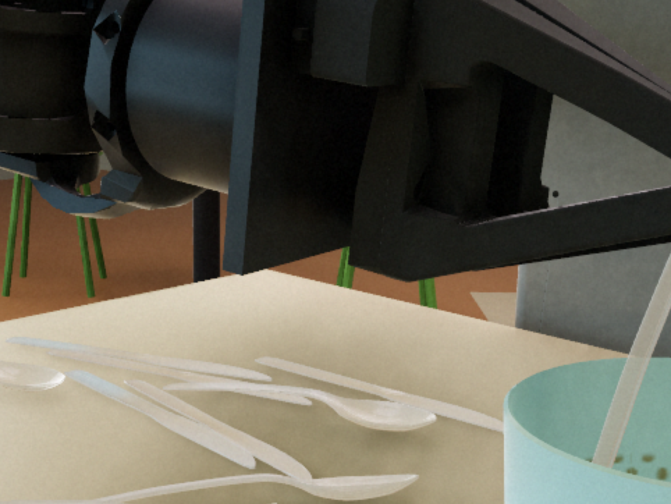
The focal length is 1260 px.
what depth is the point at <120, 426> at
584 millimeters

closer to camera: the point at <455, 394> or the point at <397, 319>?
The point at <455, 394>

Based on this photo, what's the distance between the point at <309, 418> and the point at <134, 425>?
84 millimeters

Which one's nearer, the point at <138, 339> or the point at <134, 425>?
The point at <134, 425>

From where this photo was taken, how far away is the point at <2, 114>?
360 millimeters

